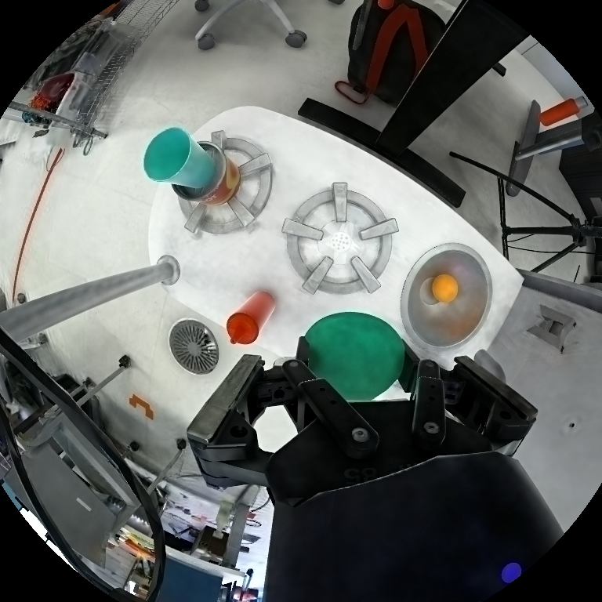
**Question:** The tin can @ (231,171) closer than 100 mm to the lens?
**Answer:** No

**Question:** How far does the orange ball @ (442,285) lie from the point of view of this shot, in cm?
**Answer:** 32.5 cm

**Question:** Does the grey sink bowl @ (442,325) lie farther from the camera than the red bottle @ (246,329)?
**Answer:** Yes

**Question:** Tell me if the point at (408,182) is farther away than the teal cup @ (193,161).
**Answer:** Yes

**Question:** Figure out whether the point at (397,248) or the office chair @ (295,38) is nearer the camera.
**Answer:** The point at (397,248)

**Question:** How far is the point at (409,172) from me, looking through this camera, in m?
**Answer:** 0.639 m

